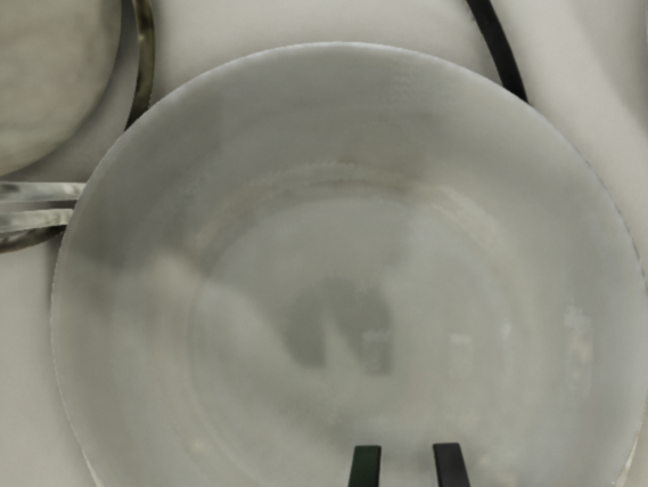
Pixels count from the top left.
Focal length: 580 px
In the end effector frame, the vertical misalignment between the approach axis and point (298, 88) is 9.6 cm up.
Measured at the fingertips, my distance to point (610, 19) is 14.0 cm.
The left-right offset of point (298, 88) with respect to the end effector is 2.8 cm left.
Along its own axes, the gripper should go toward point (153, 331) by 7.6 cm left and 2.9 cm up.
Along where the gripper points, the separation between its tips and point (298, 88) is 2.4 cm.
